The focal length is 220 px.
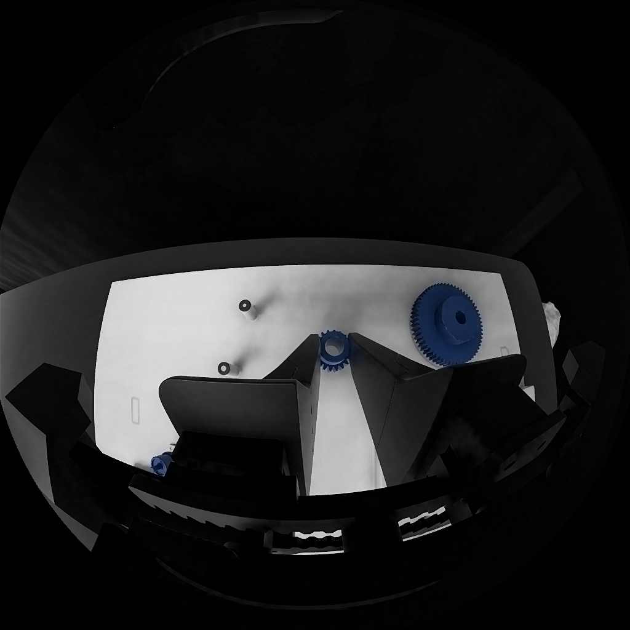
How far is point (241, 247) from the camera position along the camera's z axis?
0.174 m

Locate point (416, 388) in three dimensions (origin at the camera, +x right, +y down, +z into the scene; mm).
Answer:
(25, 18, 49)

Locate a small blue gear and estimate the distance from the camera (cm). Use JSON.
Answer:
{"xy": [329, 362], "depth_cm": 10.4}

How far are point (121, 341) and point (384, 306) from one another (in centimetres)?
21.2

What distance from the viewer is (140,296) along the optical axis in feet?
0.493

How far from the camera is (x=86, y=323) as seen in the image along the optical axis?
14.6cm

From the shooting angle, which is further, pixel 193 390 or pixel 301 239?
pixel 301 239

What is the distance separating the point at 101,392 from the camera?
121mm

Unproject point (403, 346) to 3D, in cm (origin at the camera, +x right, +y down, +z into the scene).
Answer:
(6.0, 2.2, 14.4)

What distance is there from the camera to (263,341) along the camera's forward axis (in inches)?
5.60

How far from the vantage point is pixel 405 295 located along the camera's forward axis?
6.15 inches

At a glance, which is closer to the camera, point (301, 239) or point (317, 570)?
point (317, 570)

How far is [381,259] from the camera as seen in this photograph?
0.173 meters

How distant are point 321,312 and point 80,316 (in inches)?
10.21

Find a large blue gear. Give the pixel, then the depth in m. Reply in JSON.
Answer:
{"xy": [448, 335], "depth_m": 0.129}

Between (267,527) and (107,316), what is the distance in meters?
0.220

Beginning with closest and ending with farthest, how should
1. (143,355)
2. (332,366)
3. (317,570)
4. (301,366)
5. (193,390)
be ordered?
(317,570) < (193,390) < (301,366) < (332,366) < (143,355)

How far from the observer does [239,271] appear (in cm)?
15.9

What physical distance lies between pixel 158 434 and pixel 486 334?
26.4cm
